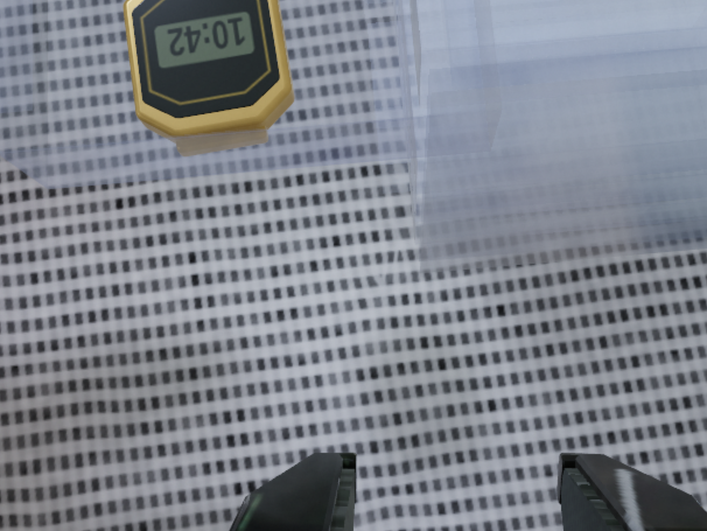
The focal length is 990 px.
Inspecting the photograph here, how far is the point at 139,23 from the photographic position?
0.647ft

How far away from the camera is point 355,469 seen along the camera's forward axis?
10.5 cm

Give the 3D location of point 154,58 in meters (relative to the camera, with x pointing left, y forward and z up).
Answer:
(0.039, 0.196, 0.041)

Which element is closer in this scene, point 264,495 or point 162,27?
point 264,495

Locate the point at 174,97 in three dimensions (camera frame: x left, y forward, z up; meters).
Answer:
(0.035, 0.194, 0.033)

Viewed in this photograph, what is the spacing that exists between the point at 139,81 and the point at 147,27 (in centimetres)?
1.1

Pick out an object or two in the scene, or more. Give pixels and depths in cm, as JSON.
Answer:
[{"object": "gold digital watch", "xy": [230, 67], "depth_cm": 19.5}]

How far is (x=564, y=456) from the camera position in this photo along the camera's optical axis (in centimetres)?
10.4

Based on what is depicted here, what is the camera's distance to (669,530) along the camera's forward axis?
0.08 meters

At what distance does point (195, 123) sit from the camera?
0.19 metres

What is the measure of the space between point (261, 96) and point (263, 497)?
11.9 centimetres

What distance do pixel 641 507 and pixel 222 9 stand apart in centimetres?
14.4

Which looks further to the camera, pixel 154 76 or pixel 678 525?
pixel 154 76

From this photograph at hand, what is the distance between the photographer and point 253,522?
8.0 cm

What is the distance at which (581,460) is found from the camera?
10.2cm

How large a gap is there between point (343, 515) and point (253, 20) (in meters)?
0.13

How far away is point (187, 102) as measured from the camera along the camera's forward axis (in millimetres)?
194

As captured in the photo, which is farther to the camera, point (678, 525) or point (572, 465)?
point (572, 465)
